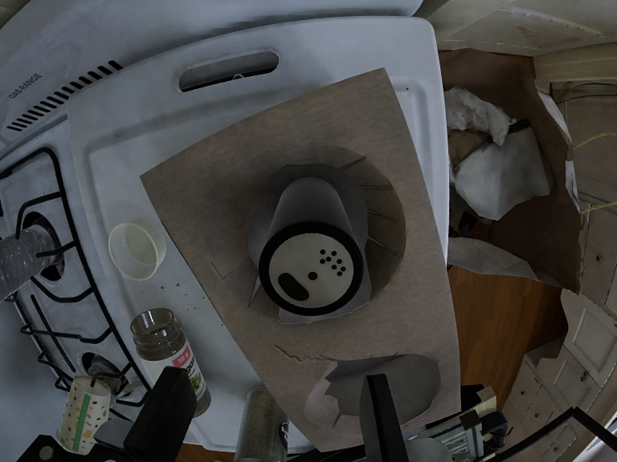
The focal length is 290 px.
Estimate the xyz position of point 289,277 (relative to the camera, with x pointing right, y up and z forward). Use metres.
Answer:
(-0.007, -0.016, 0.099)

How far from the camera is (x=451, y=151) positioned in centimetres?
36.7

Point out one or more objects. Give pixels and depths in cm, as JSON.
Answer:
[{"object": "stove grate", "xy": [43, 149], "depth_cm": 20.4}, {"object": "white paper", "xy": [481, 184], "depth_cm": 33.6}, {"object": "white cabinet door", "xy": [600, 349], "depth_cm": 79.2}]

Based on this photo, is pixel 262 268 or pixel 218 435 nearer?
pixel 262 268

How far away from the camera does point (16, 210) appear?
0.829 ft

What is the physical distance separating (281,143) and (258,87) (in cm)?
8.8

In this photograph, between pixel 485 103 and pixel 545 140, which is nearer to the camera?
pixel 545 140

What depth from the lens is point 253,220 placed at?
18.8cm

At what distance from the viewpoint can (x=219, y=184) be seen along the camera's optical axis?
0.106m

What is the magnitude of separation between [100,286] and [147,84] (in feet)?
0.745

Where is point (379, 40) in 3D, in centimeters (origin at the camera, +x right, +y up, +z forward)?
(4.6, 12.2, 15.1)

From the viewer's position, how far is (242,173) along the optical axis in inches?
4.17

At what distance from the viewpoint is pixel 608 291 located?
77.5 centimetres

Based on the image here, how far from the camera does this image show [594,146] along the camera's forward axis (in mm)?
779

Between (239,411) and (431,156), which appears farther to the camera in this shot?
(239,411)

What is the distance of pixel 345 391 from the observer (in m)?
0.217

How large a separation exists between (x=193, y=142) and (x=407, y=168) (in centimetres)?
13.9

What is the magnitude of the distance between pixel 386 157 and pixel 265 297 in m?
0.079
